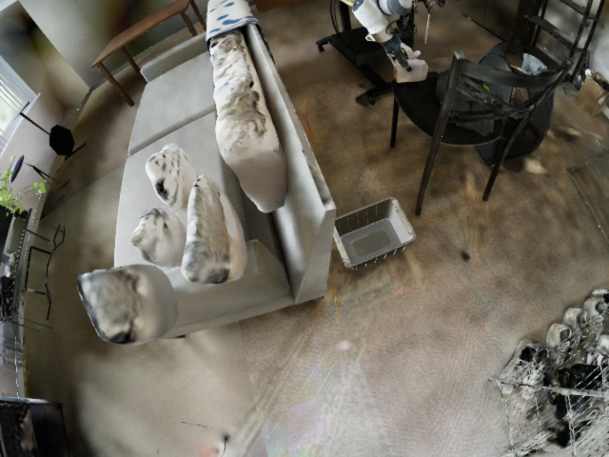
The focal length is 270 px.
- Give me the direct distance from the shoe rack at pixel <553, 389> to the headset at pixel <418, 69>. Reply in plain English.
- It's about 1228 mm.
- How much distance separates the camera from the plastic storage box at pixel <354, 241>? Reply in plain English.
- Maybe 1318 mm.
- please estimate depth for the headset at pixel <418, 69>
Reply in plain English.
- Close to 921 mm.
- Work out how much farther the open carton at pixel <584, 94> lies from the camera than the shoe rack at pixel <553, 389> does. Reply in plain English.
- 769 mm farther.
- Which is the closer of the two, point <443, 317> or point <220, 203>? Reply in plain English.
- point <220, 203>
- Estimate the distance that separates the black chair at pixel <422, 113> and the open carton at pixel <584, 94>. Reply in plain English.
- Somewhere around 1998 mm.
- Could you estimate how far the black chair at pixel <422, 113> is from the camera? Reply in plain English.
- Depth: 971 mm.
